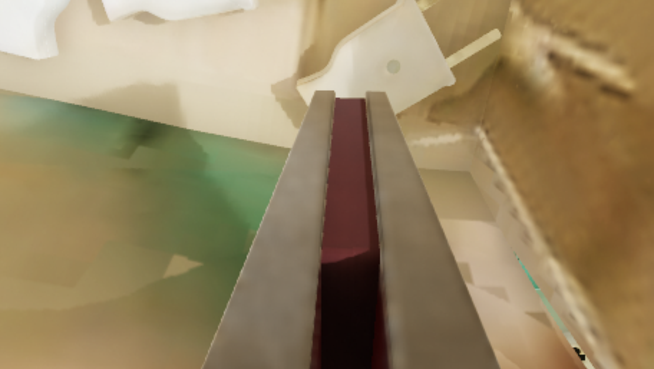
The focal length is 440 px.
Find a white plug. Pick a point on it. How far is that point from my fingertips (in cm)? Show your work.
Where the fingertips would meet: pixel (347, 159), depth: about 7.8 cm
White plug: pixel (367, 61), depth: about 12.8 cm
Ahead = object depth - fingertip depth = 12.8 - 7.8 = 5.0 cm
Right of the fingertips: about 0.9 cm
Down from the fingertips: about -3.0 cm
Total distance = sqrt(ahead^2 + right^2 + down^2) = sqrt(5.0^2 + 0.9^2 + (-3.0)^2) = 5.9 cm
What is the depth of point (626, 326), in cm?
8.9
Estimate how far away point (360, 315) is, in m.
0.04
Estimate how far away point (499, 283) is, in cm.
12.0
